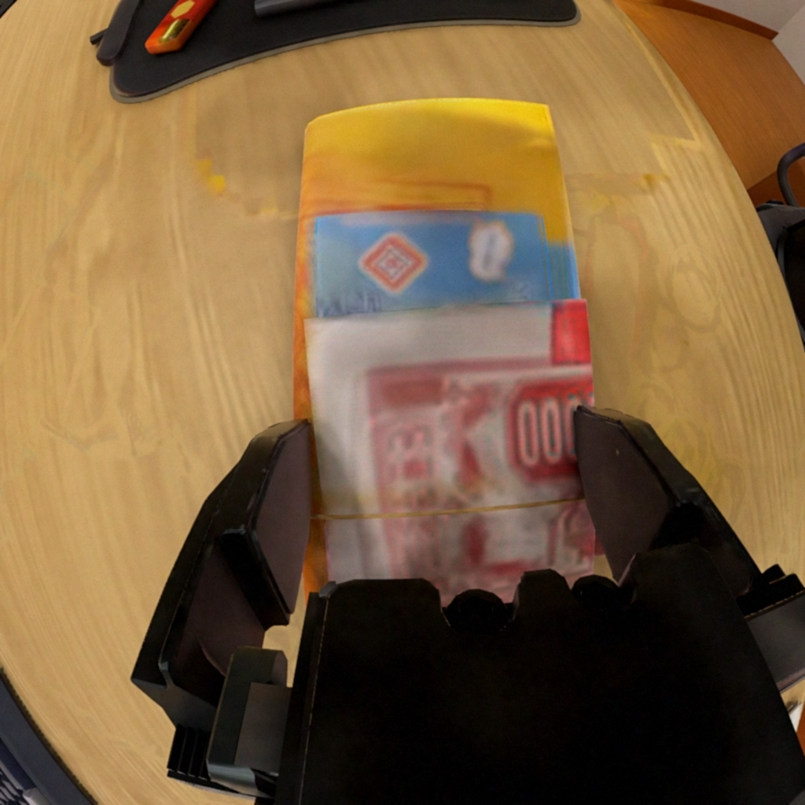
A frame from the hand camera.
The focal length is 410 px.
finger-to-red lighter located at [172, 30] gap	8.8 in
